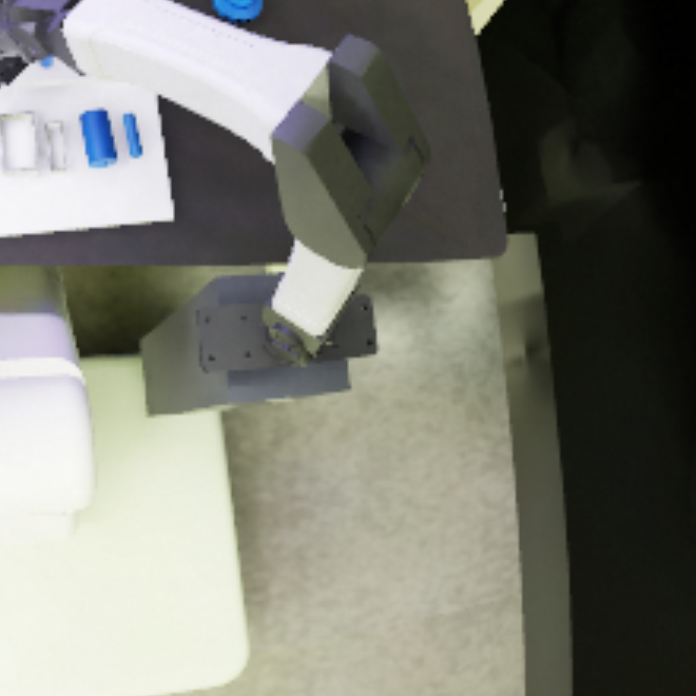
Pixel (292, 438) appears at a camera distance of 1.91 metres.
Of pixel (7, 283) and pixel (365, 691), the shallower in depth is pixel (7, 283).
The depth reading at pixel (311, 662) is 1.88 metres.
